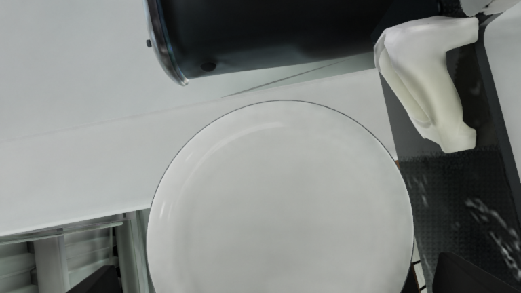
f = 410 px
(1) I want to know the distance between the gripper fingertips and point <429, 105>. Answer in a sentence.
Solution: Point <429, 105> lies roughly 0.36 meters from the fingertips.
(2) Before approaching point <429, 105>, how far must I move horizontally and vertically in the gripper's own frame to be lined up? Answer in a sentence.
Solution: The sideways and vertical offset from the gripper's axis to point <429, 105> is 0.17 meters right and 0.07 meters down.
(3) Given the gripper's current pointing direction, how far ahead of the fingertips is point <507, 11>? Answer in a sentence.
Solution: Along the gripper's pointing direction, point <507, 11> lies ahead of the fingertips by 0.30 meters.
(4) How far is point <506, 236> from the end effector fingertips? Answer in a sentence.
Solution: Measured from the fingertips, point <506, 236> is 0.39 meters away.
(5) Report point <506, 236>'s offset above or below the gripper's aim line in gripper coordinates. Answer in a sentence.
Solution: The up/down offset of point <506, 236> from the tool axis, in the gripper's frame, is 0.19 meters down.
